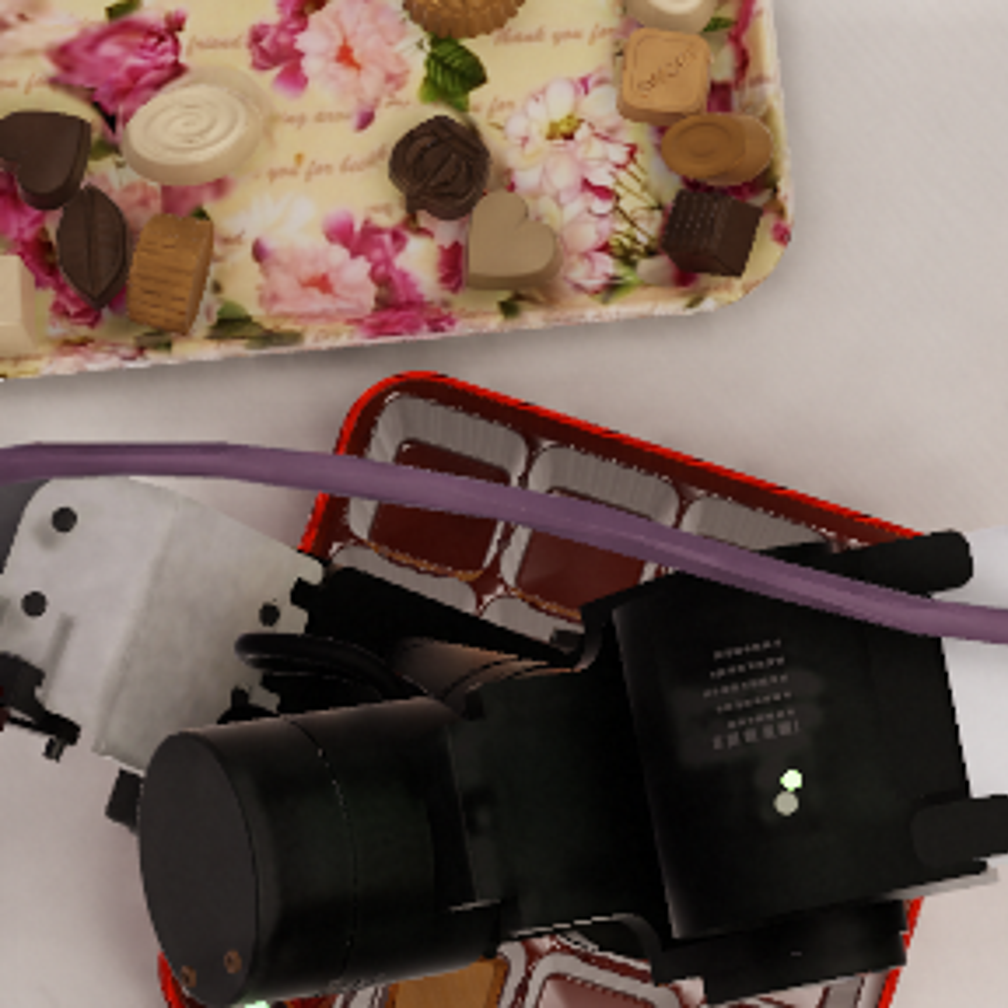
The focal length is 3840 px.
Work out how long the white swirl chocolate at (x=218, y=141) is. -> Approx. 1.5 inches.
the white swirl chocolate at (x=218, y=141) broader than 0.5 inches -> Yes.
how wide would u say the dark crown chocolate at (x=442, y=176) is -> Approx. 1.1 inches.
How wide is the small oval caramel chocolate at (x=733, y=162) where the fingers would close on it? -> Approx. 0.8 inches.
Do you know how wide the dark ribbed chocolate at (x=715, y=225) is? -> Approx. 0.9 inches.
